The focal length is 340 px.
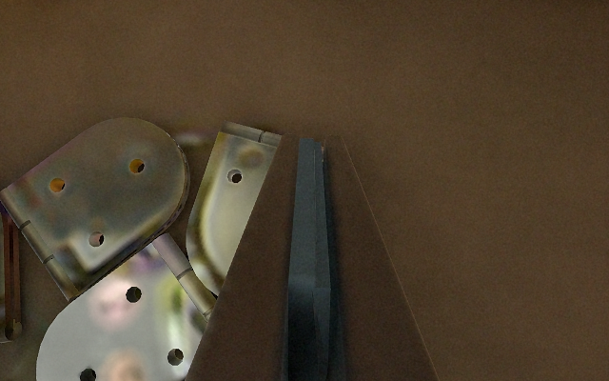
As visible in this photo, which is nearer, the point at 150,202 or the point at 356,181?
the point at 356,181

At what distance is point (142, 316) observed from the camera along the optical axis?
0.080 m

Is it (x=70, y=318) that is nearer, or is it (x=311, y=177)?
(x=311, y=177)

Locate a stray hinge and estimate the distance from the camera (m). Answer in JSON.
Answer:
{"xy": [97, 187], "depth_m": 0.086}

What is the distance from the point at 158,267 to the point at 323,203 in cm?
5.1

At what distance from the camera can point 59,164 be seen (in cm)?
8.7

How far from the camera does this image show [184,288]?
81 millimetres

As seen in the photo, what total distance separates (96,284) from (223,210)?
34mm

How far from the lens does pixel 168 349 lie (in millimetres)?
79

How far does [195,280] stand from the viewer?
8.2cm

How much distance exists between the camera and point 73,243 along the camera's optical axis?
83 mm

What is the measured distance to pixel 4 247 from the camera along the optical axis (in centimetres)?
8.3

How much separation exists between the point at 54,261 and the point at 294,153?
6.5 cm

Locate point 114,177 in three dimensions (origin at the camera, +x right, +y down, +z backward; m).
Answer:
(-0.047, -0.003, -0.086)

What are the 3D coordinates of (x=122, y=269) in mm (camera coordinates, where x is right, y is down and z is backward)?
(-43, 19, -82)

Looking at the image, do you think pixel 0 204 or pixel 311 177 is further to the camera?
pixel 0 204

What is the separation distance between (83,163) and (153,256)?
3.0cm

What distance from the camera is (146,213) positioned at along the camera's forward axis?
84mm
